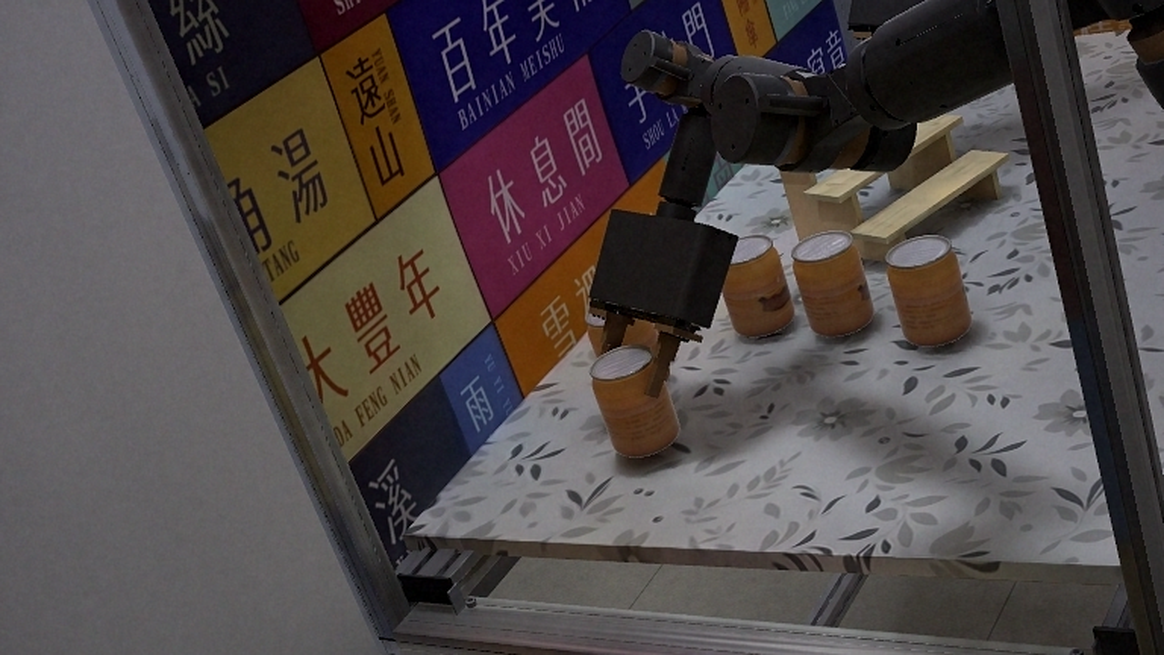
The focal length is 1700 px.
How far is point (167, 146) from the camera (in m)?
1.356
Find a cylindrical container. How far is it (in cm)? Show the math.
Location: (928, 307)
Edges: (915, 238), (942, 345)
Apparent size = sqrt((942 - 915)^2 + (345 - 238)^2) = 110 px
Real size: about 10.5 cm
Distance = focal length * real size / apparent size = 1700 * 10.5 / 110 = 162.3 cm
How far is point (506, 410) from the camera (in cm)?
174.6
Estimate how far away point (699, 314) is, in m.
1.514
